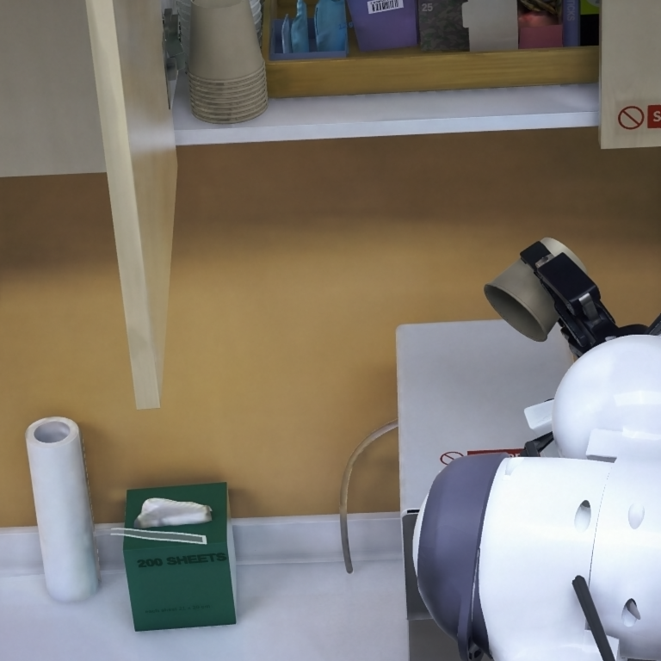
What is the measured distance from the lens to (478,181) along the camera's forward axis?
2.212 metres

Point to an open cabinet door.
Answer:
(122, 76)

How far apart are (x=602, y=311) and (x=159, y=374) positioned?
0.394 meters

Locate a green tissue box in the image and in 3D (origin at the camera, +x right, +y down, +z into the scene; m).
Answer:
[191,564], at (-0.155, 0.260, 2.312)

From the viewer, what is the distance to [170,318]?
2.305 m

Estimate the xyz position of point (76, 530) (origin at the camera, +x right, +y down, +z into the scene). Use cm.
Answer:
(-29.0, 22.8, 236.8)

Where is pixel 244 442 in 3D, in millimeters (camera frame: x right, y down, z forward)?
(-99, 129, 2390)

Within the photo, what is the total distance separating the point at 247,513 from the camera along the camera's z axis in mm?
2442

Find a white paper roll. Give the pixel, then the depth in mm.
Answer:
(61, 560), 2383 mm

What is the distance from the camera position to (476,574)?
115.8 centimetres

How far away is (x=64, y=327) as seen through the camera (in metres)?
2.313

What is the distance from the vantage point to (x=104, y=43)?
1.377 metres

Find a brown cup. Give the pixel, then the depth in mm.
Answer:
(514, 300), 1826 mm

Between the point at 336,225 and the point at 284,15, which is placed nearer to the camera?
the point at 284,15

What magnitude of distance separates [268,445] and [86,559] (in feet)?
0.813

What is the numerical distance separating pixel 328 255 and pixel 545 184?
0.810 feet

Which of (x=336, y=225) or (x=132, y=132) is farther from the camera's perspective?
(x=336, y=225)

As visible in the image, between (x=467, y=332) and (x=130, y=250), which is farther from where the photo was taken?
(x=467, y=332)

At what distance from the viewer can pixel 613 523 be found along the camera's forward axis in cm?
114.0

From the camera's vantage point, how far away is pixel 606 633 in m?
1.149

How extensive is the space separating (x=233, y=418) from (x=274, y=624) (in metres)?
0.238
